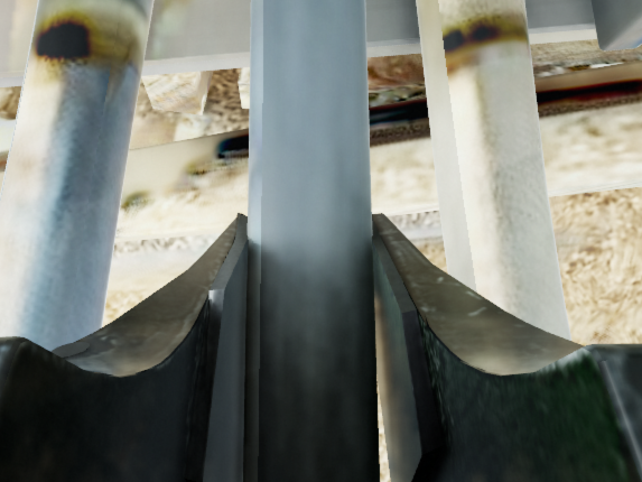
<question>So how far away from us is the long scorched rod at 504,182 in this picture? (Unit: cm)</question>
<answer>18.4</answer>
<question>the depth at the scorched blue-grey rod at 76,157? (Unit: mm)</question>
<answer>165</answer>
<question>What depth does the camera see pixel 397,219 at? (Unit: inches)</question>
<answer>31.2</answer>
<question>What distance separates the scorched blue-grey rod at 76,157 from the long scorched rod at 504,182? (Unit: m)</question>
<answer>0.126</answer>
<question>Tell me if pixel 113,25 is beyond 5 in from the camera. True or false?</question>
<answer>True.</answer>
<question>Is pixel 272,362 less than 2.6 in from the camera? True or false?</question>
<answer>False.</answer>
